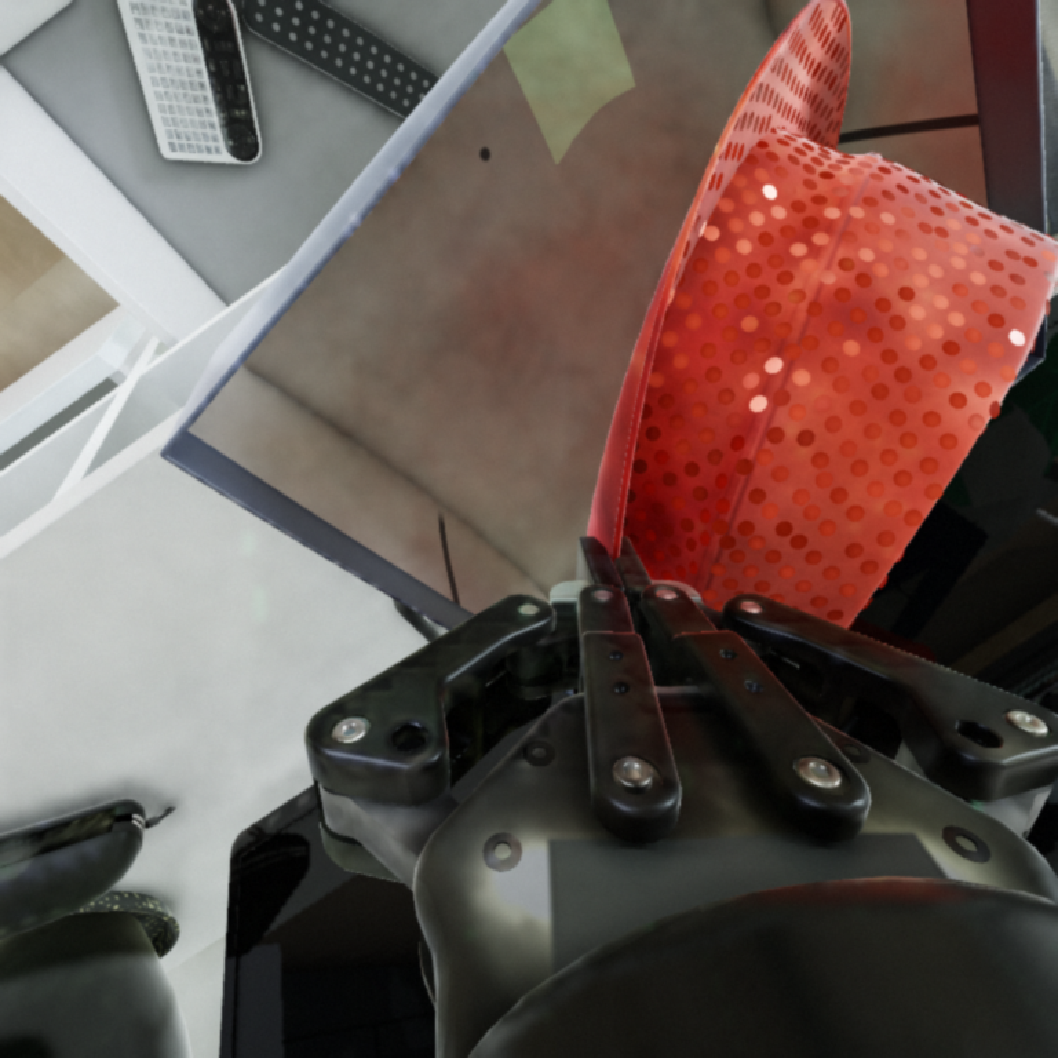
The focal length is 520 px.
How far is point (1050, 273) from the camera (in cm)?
15.5
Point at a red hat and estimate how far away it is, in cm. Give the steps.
Location: (787, 386)
Edge pixels: (669, 255), (1001, 405)
Span in pixels = sqrt((1001 - 669)^2 + (405 - 255)^2) = 364 px
Physical span: about 10.1 cm
Depth = focal length * physical span / span in pixels = 520 * 10.1 / 364 = 14.4 cm
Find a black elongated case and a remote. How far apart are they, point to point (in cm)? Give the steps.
Black elongated case: pixel (81, 874), depth: about 35.2 cm
Remote: pixel (168, 50), depth: about 48.2 cm
Gap across the image: about 67.8 cm
Depth gap = 48.2 - 35.2 = 13.0 cm
Straight-line distance = sqrt(gap across the image^2 + depth gap^2) = sqrt(67.8^2 + 13.0^2) = 69.0 cm
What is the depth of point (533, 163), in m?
0.248
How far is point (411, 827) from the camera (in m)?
0.076
